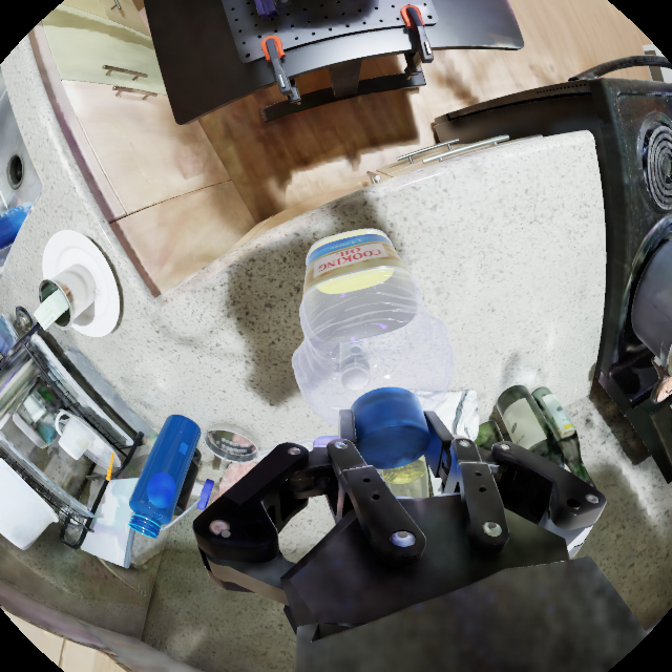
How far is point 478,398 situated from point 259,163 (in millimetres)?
1147

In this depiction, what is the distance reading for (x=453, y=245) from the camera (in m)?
0.386

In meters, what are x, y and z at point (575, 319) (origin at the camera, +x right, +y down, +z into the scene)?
(0.463, -0.031, 0.444)

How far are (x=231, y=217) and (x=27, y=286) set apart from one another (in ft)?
2.173

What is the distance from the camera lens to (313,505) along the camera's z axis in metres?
0.707

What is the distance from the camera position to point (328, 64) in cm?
30.9

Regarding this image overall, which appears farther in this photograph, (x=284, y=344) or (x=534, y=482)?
(x=284, y=344)

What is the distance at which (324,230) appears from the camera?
1.250 feet

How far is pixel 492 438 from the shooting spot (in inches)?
21.73

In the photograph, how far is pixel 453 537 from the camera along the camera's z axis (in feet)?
0.217

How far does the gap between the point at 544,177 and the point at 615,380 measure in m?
0.457

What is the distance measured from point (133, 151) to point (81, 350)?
47.8 cm

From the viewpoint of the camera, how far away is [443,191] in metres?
0.344

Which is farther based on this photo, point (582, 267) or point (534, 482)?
point (582, 267)

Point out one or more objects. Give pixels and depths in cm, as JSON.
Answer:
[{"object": "blue water bottle", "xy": [179, 445], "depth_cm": 53.5}, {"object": "white plate", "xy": [105, 308], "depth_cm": 44.1}, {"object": "black dish rack", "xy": [107, 428], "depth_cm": 60.4}, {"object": "oil bottle", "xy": [394, 342], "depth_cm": 16.2}]

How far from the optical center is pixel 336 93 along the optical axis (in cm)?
76.9

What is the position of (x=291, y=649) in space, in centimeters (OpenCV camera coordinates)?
(-9.8, 68.7, 38.6)

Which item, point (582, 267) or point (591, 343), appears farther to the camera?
point (591, 343)
